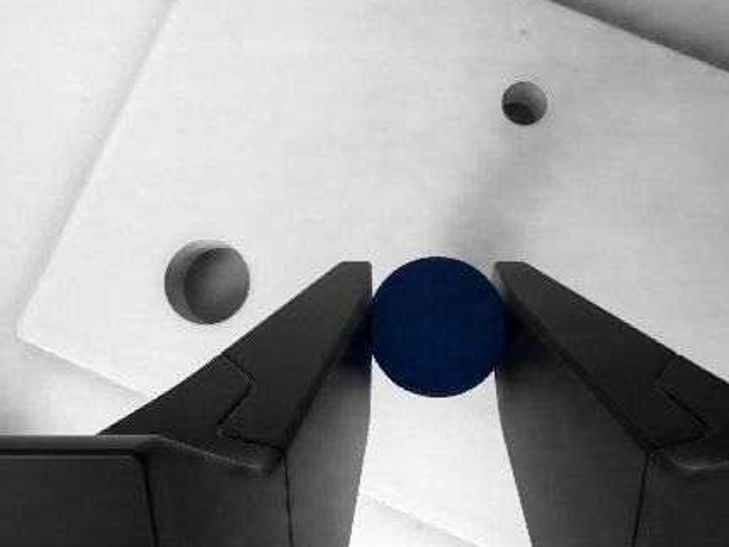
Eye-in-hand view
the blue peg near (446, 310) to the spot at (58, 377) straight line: 11.2 cm
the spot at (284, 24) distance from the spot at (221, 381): 11.3 cm
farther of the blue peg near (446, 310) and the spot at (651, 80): the spot at (651, 80)
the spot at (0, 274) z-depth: 17.7 cm
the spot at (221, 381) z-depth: 6.9 cm
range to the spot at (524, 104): 17.5 cm
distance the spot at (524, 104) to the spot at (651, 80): 2.8 cm
